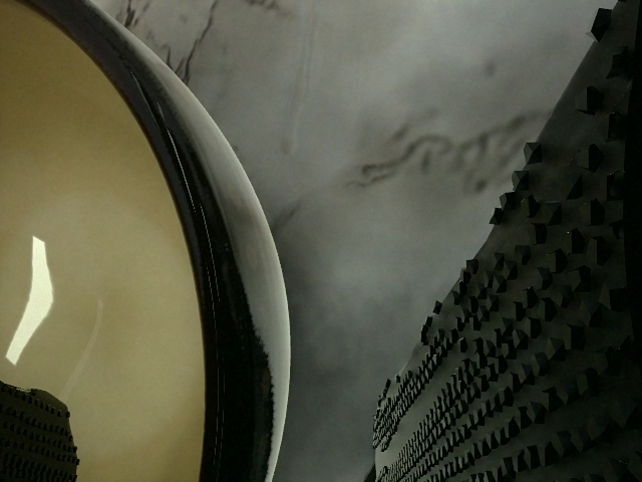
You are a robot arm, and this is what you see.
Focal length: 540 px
### The point at <270, 7> is how far from the camera in millimeters? Just the number.
117

### What's the distance to the point at <546, 363> from the camera position in millimeters? Just the number.
21

### what is distance of the point at <522, 55> to the camera
Report lengths in millimeters. Just the number.
101

### depth from camera for the point at <11, 212>
Report lengths in millimeters. Just the number.
116

